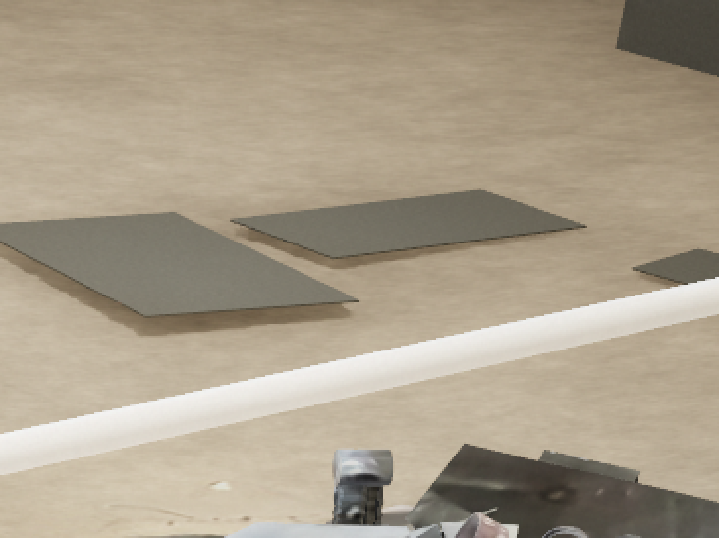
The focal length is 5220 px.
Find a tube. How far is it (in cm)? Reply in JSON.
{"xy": [346, 462], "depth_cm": 418.3}
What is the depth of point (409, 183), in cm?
573.4
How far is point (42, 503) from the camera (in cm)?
459.8
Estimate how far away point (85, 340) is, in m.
5.091
